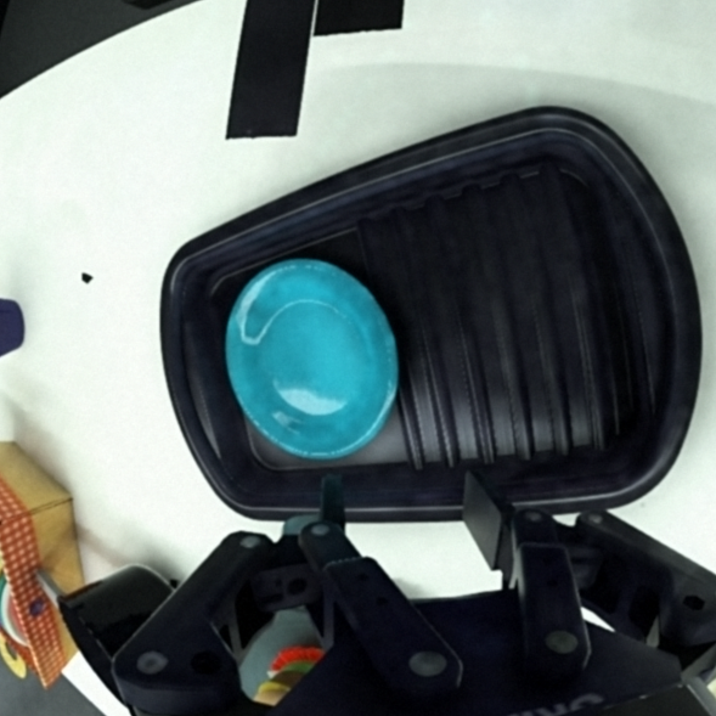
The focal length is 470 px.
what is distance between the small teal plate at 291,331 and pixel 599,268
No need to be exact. 0.15m.
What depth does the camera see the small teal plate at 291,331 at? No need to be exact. 0.23m.
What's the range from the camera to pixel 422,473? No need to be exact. 0.21m.
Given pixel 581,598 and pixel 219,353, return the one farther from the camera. Pixel 219,353.
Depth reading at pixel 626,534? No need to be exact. 0.11m.
